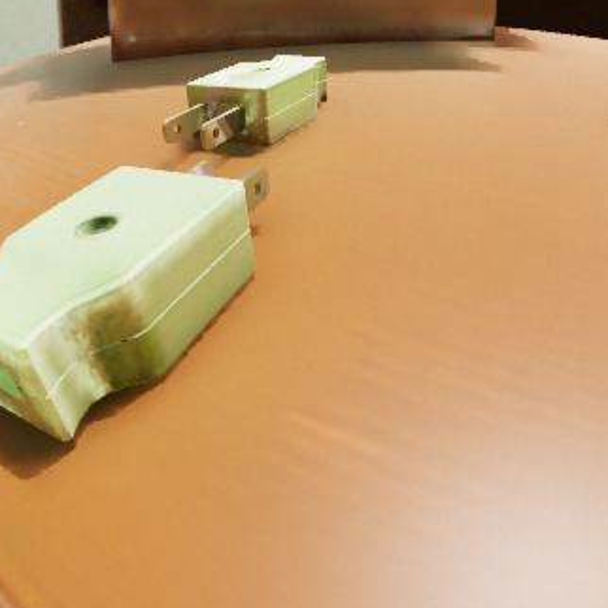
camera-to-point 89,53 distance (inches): 12
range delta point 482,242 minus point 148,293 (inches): 1
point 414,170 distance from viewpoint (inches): 5
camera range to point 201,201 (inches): 3
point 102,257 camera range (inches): 3
